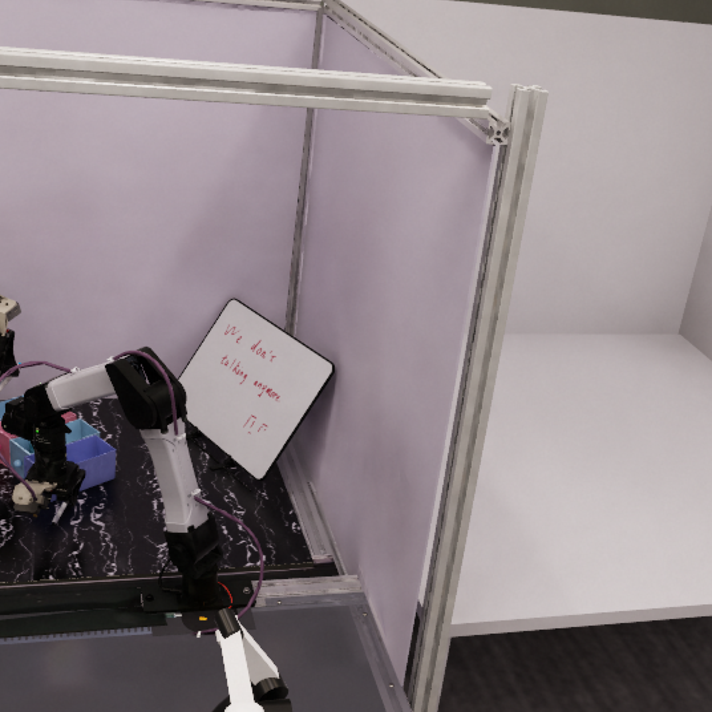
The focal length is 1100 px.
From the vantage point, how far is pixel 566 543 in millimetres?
2290

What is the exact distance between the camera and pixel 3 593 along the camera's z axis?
1.953m

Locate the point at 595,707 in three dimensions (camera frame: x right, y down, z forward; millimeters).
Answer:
(651, 954, 2936)

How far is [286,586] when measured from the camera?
6.692 feet

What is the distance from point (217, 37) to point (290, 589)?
1162mm

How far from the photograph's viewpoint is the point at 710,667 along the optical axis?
10.300ft

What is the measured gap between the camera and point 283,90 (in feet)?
4.432

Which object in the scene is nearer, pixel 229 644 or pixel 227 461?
pixel 229 644

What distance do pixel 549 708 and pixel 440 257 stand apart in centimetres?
172.4

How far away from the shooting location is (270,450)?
7.668 ft

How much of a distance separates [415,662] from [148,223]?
1187 millimetres

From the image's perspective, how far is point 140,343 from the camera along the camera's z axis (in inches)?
102.73

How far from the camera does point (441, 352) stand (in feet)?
5.361

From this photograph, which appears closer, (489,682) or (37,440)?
(37,440)

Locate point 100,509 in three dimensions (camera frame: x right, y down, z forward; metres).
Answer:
(-0.513, 0.308, 2.207)

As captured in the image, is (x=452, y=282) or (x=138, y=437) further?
(x=138, y=437)

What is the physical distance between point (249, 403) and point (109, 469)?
0.337 m
